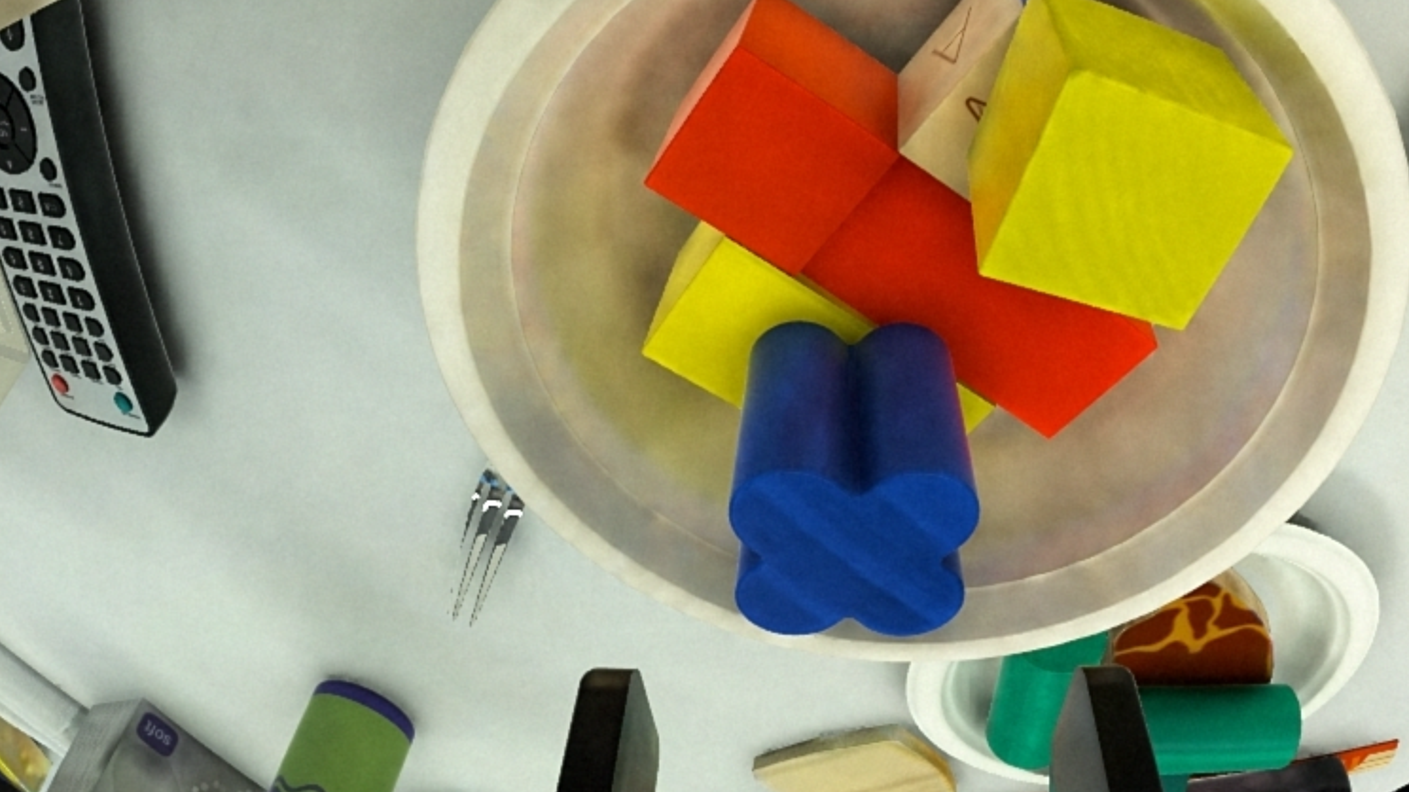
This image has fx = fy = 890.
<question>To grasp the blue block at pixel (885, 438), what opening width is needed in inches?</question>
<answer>1.3 inches</answer>
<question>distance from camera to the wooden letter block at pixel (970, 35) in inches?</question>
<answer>5.1 inches</answer>
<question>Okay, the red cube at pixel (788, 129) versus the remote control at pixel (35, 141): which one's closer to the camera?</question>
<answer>The red cube</answer>
